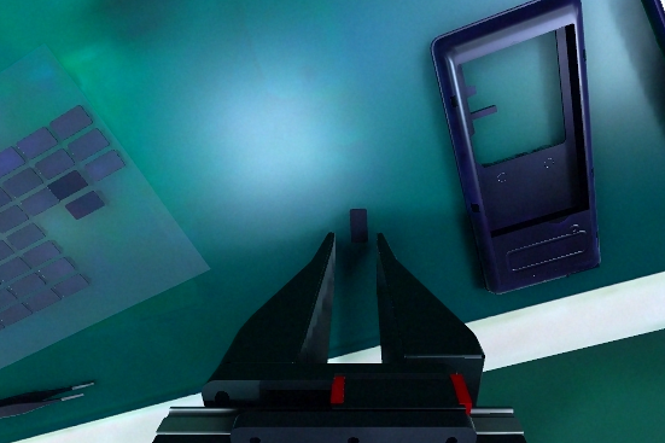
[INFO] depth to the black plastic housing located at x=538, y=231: 0.149 m.
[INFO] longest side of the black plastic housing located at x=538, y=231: 0.119 m.
